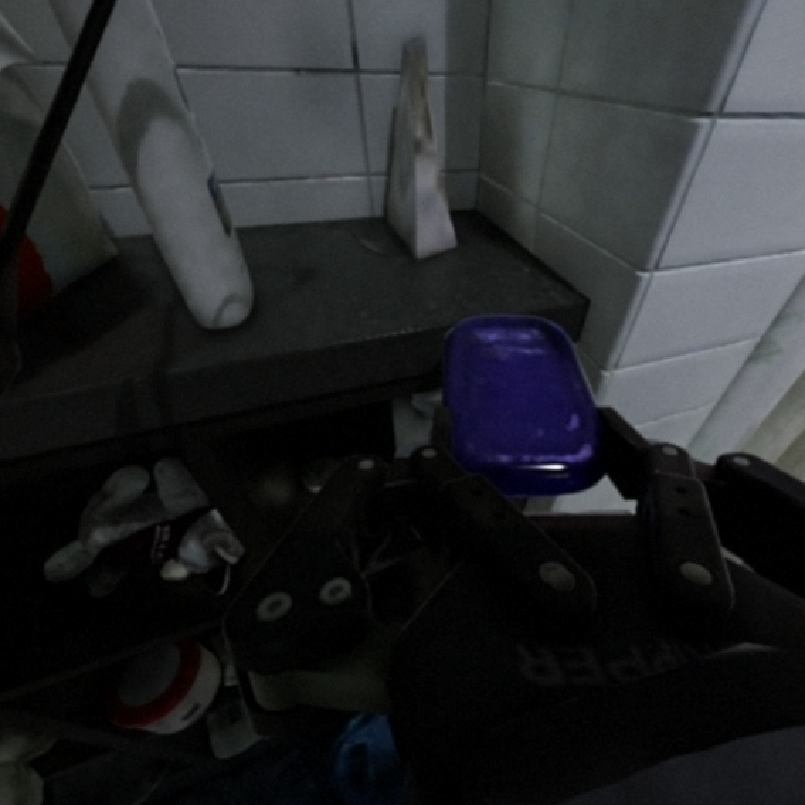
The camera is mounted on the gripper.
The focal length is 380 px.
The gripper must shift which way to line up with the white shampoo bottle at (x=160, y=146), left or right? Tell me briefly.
Left, no doubt.
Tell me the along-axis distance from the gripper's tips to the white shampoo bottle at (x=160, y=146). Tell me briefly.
The white shampoo bottle at (x=160, y=146) is 4.1 cm ahead.
